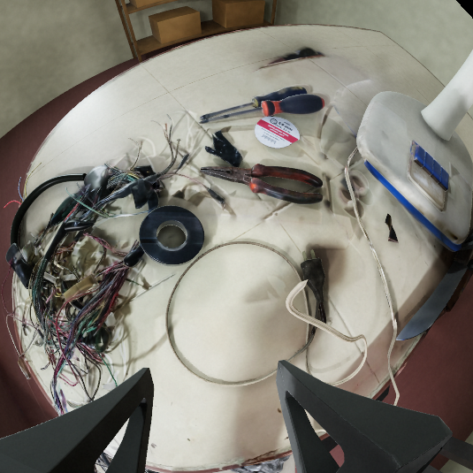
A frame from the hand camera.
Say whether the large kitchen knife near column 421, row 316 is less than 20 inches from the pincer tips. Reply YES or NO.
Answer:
YES
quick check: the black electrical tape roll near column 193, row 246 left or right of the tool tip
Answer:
Left
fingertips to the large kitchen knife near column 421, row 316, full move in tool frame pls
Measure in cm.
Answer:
Right 28.8 centimetres; down 6.5 centimetres; forward 11.3 centimetres
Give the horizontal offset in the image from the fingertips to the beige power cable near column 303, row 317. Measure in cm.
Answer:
Right 6.3 centimetres
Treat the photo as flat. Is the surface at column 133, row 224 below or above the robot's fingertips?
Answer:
Above
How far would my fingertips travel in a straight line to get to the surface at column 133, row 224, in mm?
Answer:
~245 millimetres
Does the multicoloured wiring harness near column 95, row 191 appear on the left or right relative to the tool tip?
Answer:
Left
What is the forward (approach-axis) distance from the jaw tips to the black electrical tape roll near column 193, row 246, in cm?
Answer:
~18.1 centimetres
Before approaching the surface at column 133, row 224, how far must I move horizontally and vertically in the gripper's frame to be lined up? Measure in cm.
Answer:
Left 9.9 centimetres; up 4.3 centimetres
